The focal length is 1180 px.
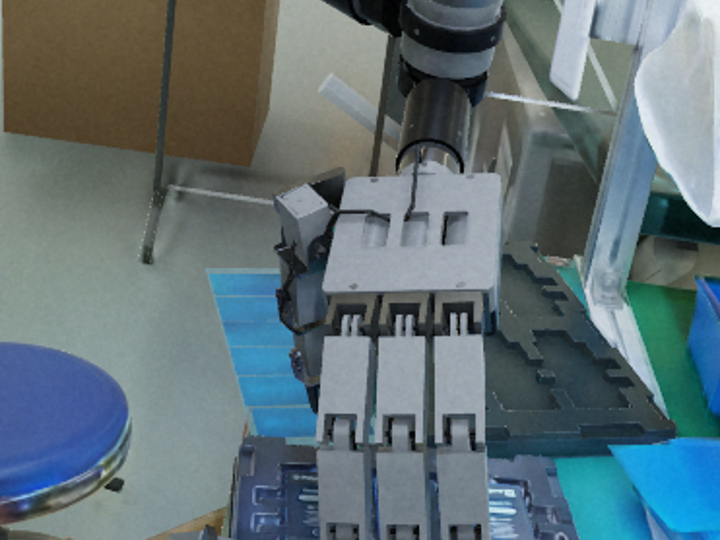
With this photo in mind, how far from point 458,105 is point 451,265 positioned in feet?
0.582

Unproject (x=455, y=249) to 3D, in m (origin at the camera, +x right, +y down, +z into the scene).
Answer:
(0.057, -0.012, 0.702)

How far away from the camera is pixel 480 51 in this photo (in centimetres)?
84.0

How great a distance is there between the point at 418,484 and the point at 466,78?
341 millimetres

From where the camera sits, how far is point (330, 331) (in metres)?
0.672

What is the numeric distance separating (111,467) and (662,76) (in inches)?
31.03

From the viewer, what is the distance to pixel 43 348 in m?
1.510

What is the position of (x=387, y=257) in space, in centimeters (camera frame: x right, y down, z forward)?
(1.6, -0.7, 70.5)

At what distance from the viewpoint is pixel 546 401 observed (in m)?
0.949

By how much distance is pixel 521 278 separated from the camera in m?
1.145

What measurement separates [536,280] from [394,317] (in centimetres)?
48.1

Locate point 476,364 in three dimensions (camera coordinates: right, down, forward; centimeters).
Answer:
(6.4, 5.2, 64.8)

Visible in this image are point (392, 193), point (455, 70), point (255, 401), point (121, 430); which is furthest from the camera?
point (121, 430)

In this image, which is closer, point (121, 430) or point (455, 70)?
point (455, 70)

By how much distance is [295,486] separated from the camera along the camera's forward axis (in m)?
0.803

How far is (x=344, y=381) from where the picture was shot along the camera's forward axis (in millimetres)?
658

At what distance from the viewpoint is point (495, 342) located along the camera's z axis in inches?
40.33

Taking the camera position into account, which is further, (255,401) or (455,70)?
(255,401)

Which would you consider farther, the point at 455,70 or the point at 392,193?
the point at 455,70

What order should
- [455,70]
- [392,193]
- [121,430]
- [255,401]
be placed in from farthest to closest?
[121,430]
[255,401]
[455,70]
[392,193]

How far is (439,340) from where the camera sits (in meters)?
0.656

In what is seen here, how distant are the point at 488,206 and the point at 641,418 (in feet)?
0.961

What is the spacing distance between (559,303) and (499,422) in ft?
0.739
